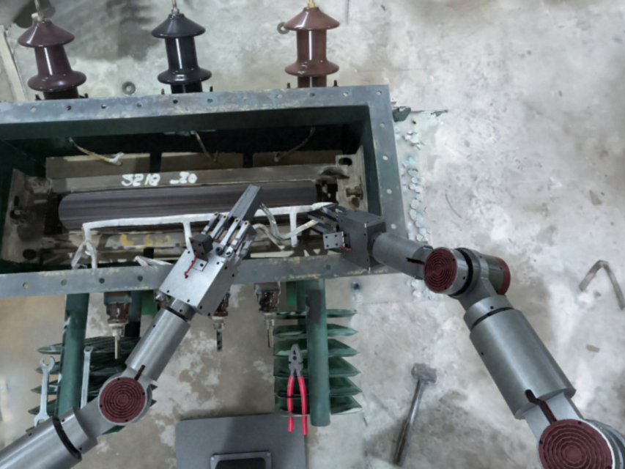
Say the depth of the long ring spanner at (85, 379). Measure in cm.

105.2

What's the distance from my viewpoint to the bent strip at (590, 275), in cm?

181.0

So how far away from us is the spot at (316, 357) in this picture, in cm?

108.3

Are the camera and the hammer at (420, 374) separated by more than 70 cm?

yes

I'd like to know which is nearer the camera: the wooden lath at (5, 55) or the red handled pliers at (297, 363).

red handled pliers

